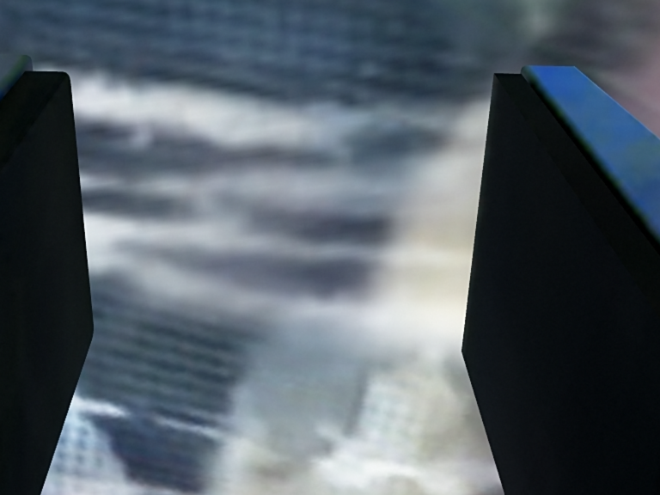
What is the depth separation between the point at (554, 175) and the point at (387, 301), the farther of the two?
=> The camera's distance to the point at (387, 301) is greater than its distance to the point at (554, 175) by 79 millimeters.
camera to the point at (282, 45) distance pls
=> The camera sees the point at (282, 45) at a depth of 115 millimeters.
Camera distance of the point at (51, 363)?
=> The camera depth at the point at (51, 363) is 64 millimeters.
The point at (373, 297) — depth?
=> Looking through the camera, the point at (373, 297) is about 131 millimeters away.
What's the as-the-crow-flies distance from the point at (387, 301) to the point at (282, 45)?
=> The distance from the point at (387, 301) to the point at (282, 45) is 39 millimeters.
